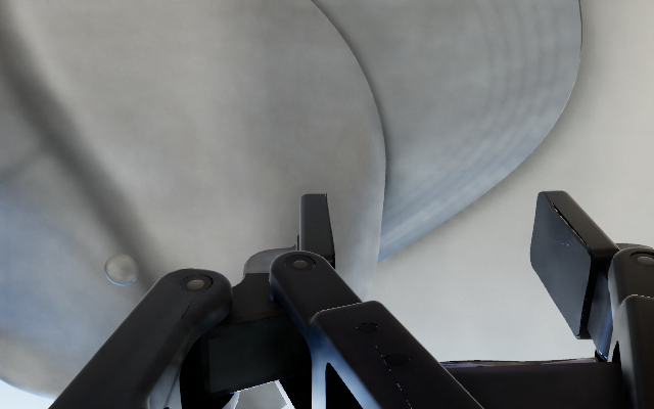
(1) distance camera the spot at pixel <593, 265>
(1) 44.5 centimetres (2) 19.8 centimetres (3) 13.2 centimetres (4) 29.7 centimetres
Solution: 3
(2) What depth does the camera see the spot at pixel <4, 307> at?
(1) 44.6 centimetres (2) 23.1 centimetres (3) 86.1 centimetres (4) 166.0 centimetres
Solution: 2
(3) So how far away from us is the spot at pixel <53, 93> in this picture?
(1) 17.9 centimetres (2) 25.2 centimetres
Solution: 1
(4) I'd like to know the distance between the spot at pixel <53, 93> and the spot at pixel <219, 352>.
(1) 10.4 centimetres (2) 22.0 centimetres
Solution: 1
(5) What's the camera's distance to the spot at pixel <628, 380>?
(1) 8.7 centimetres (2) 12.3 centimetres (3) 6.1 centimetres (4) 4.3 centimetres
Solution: 1
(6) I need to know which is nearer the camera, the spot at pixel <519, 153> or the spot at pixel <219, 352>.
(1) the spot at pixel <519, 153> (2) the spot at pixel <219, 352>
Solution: 2
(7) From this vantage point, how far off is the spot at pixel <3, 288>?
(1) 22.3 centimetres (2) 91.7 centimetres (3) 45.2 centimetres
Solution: 1
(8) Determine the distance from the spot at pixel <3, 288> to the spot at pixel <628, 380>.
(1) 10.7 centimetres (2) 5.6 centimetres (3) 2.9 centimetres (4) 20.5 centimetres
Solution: 4
